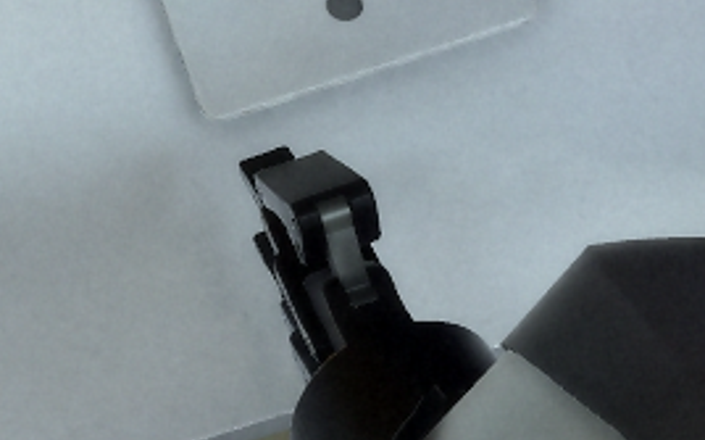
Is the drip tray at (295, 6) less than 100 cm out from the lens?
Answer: yes
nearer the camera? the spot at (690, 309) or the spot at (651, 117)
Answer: the spot at (690, 309)
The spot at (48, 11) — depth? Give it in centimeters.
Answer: approx. 61.0 cm
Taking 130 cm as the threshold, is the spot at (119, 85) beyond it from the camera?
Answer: no
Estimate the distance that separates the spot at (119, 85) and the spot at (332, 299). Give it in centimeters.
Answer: approx. 26.5 cm
